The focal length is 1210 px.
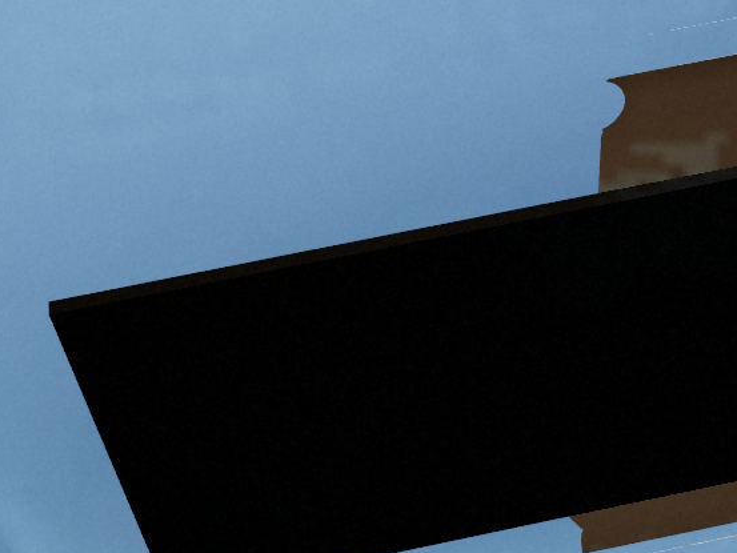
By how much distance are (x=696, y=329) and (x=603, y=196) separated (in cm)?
3.1

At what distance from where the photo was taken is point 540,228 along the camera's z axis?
143 mm

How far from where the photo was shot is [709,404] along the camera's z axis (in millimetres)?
178

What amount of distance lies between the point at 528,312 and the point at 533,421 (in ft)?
0.081

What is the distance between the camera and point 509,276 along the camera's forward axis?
0.486 feet

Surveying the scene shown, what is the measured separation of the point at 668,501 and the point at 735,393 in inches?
1.22

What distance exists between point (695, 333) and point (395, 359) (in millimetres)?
42

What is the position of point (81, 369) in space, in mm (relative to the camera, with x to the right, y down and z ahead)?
(-35, 11, 145)

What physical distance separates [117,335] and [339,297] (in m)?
0.027

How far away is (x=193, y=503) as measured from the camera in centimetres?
17.1

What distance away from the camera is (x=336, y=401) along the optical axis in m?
0.160

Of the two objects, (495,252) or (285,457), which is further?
(285,457)

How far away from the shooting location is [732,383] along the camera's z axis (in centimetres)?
17.5

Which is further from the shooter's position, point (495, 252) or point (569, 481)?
point (569, 481)

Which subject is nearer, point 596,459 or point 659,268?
point 659,268

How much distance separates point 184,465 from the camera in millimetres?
164

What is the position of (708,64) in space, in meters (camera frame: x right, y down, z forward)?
(0.037, -0.023, 0.132)

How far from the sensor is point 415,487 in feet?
0.587

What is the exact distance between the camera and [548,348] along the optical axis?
160mm

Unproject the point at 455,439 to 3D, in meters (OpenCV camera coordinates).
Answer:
(0.012, 0.023, 0.172)

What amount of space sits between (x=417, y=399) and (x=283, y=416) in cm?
1.8
